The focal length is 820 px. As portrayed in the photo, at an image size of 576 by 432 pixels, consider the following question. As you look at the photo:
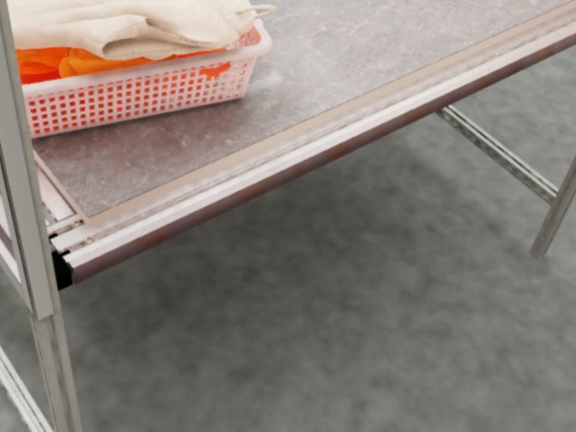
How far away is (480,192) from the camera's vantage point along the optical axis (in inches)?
84.71

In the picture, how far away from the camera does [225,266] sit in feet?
6.238

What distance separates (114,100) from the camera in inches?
39.34

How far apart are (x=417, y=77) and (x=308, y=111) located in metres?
0.201

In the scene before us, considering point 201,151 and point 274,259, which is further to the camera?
point 274,259

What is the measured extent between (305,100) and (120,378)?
2.733 feet

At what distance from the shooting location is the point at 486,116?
2369mm

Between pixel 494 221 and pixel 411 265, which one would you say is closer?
pixel 411 265

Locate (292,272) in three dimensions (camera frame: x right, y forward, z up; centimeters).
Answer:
(1.2, 191.0, -13.0)

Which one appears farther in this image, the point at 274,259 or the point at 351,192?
the point at 351,192

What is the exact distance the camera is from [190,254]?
191.5 cm

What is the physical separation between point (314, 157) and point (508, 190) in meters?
1.225

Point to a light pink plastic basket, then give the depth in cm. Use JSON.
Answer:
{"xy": [228, 91], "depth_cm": 107.0}

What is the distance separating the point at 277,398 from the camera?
1681 mm

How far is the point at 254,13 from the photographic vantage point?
1.056 m

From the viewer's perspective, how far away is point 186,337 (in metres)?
1.760

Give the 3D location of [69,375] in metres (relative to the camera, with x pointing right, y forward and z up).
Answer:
(-0.276, 1.036, -0.201)

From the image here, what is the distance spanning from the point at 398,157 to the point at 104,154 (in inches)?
52.08
